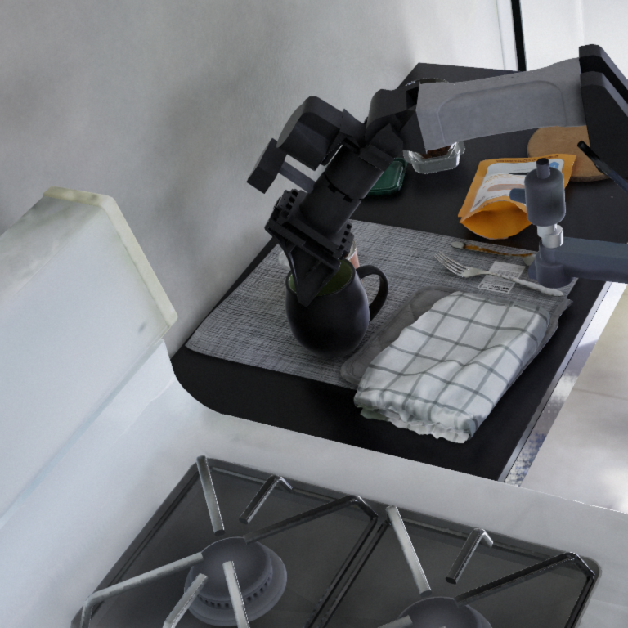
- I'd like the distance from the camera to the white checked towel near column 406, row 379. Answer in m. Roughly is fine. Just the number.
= 1.7
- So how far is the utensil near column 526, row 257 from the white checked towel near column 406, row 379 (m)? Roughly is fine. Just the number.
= 0.3
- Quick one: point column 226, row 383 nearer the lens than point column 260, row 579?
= No.
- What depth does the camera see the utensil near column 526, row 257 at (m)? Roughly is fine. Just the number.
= 1.8
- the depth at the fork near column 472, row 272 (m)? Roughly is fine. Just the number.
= 1.9
